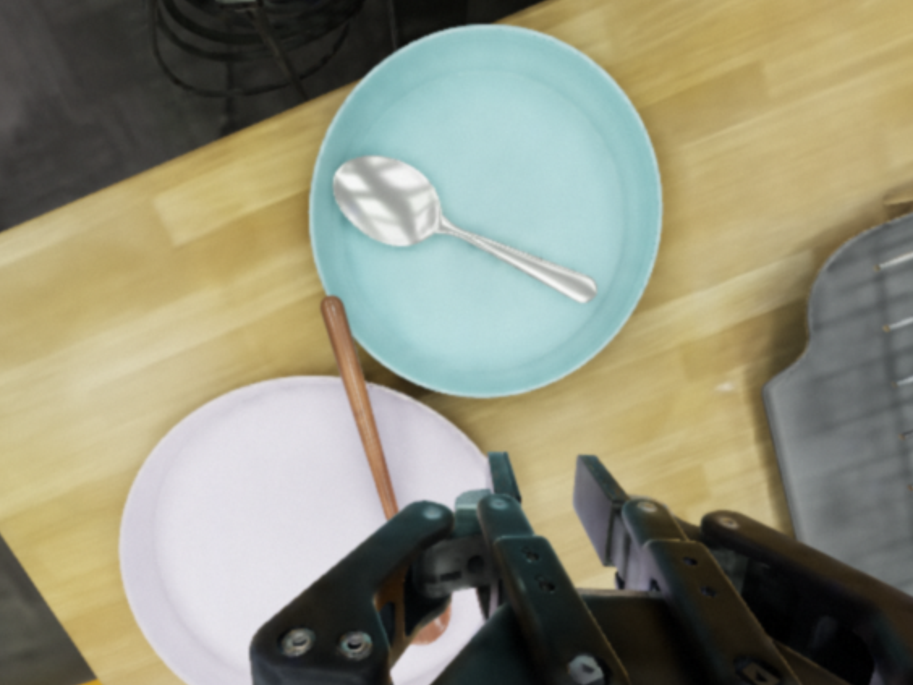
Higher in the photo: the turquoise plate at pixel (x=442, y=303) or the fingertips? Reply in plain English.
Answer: The turquoise plate at pixel (x=442, y=303) is higher in the photo.
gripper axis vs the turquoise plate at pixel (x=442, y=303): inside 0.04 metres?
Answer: No
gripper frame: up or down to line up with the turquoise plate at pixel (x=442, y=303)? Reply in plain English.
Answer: In the gripper's own frame, the vertical direction toward the turquoise plate at pixel (x=442, y=303) is up.
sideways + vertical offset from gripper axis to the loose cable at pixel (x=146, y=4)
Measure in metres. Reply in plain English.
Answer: The lateral and vertical move bringing the gripper in line with the loose cable at pixel (x=146, y=4) is 0.200 metres left and 0.215 metres up.
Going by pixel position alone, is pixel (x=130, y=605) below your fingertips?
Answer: Yes.
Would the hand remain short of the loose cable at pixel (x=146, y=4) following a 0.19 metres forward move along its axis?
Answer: No
